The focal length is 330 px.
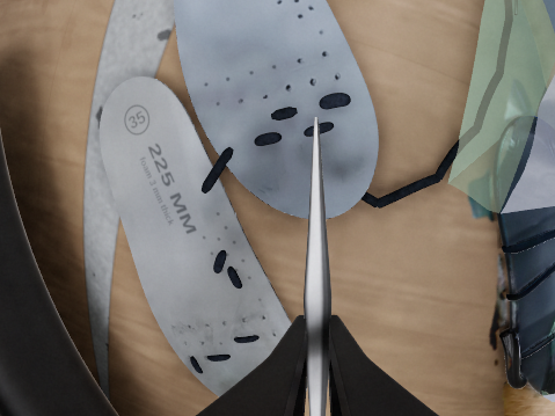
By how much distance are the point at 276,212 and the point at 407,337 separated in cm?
11.1

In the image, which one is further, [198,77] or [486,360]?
[486,360]

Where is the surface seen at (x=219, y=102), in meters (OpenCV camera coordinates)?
(-0.029, -0.052, 0.156)

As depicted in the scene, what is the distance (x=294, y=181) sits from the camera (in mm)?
157

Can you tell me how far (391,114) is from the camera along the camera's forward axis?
0.15 m

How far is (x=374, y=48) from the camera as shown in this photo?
145mm

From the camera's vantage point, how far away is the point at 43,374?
4.94 inches

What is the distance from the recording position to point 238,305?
18.2 cm

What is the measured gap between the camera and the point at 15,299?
4.91 inches

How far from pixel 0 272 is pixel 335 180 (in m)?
0.17

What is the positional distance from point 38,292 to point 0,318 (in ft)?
0.10

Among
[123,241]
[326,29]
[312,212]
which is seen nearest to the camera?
[312,212]

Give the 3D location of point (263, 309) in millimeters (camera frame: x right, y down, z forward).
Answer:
(-8, 58, 181)

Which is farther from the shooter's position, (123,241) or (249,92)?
(123,241)

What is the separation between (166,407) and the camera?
0.720 ft

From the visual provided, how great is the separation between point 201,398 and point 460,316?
18.9 cm

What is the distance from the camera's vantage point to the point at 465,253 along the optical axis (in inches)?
6.40
